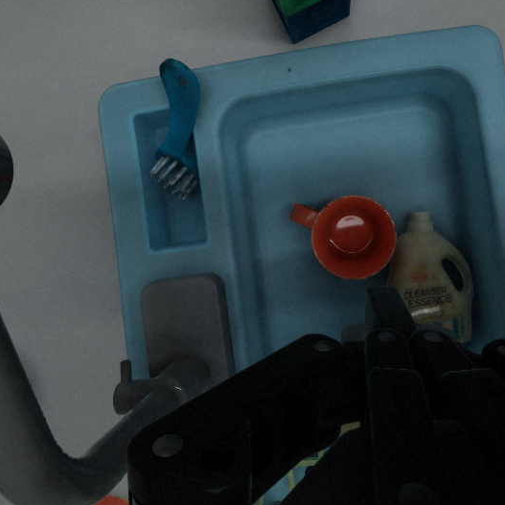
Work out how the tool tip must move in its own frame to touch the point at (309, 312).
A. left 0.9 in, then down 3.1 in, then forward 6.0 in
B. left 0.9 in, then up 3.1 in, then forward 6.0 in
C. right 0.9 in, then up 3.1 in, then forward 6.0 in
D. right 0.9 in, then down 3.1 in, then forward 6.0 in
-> A.
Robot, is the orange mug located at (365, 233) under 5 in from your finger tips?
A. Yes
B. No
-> B.
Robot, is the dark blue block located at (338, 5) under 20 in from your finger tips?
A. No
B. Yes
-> B.
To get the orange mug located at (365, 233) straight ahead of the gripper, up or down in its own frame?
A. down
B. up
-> A.
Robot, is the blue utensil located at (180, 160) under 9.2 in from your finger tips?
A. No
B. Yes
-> B.
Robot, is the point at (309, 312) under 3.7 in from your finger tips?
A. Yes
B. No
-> B.
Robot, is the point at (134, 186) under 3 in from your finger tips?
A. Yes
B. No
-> B.
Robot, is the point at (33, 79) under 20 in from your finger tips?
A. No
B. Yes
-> B.
